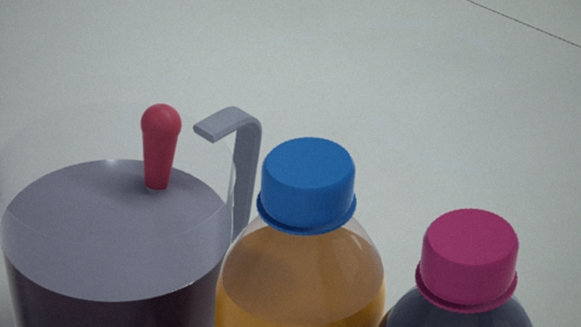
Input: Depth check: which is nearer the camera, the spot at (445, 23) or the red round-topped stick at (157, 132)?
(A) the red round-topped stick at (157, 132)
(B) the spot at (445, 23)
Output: A
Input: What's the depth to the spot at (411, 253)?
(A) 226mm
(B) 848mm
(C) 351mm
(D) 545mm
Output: B
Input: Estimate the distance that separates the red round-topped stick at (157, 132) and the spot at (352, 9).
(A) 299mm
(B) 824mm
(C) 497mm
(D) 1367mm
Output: A
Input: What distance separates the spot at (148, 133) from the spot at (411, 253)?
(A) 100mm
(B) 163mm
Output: B
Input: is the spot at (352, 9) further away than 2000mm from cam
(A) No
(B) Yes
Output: A
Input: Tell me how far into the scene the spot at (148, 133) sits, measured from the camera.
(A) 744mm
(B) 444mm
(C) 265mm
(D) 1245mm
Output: A
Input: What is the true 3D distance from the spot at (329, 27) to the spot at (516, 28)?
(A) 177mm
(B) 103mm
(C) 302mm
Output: B
